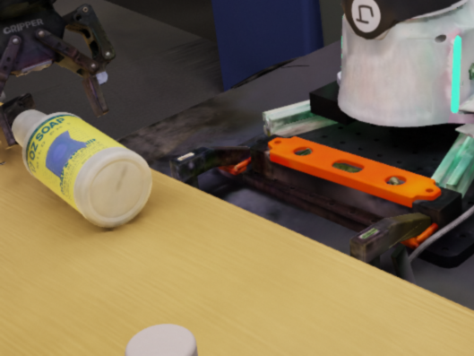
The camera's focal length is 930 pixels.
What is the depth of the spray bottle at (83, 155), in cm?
79.5
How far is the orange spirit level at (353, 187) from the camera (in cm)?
87.4
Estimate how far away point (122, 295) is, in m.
0.703
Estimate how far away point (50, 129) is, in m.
0.835
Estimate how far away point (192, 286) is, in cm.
70.8
